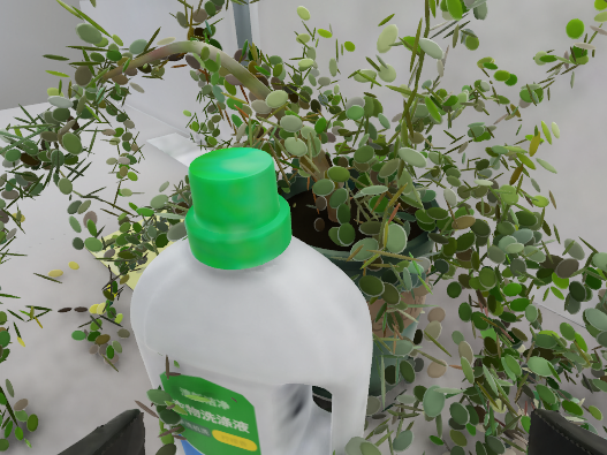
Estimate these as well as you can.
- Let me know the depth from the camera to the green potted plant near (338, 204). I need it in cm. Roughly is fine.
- The camera is 21 cm from the green potted plant near (338, 204).
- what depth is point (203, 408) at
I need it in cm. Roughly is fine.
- It's about 19 cm away.
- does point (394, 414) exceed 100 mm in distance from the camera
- yes
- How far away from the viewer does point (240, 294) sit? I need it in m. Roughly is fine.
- Its depth is about 0.15 m.
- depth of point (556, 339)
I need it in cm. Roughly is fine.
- It's about 23 cm away.
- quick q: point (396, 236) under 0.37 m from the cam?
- yes
